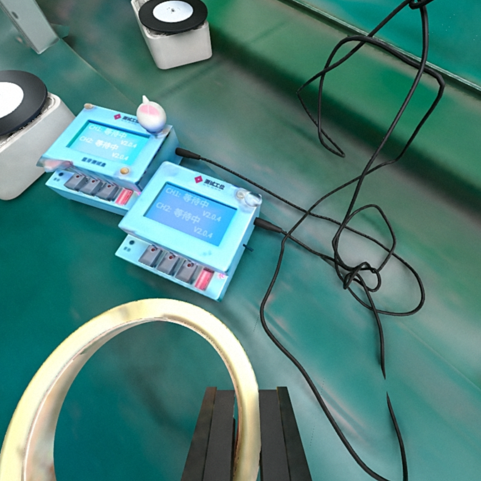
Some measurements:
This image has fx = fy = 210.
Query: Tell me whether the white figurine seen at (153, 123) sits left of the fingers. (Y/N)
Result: Y
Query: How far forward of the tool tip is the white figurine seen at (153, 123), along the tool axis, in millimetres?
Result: The fingertips would come level with the white figurine seen at (153, 123) after a forward move of 144 millimetres.
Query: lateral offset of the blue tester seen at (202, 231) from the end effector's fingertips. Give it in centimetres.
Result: Seen from the wrist camera, the blue tester seen at (202, 231) is offset from the fingertips by 3.8 centimetres to the left.
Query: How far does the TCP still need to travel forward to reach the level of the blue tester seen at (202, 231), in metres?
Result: The blue tester seen at (202, 231) lies ahead of the gripper tips, along the gripper axis, by 0.106 metres.
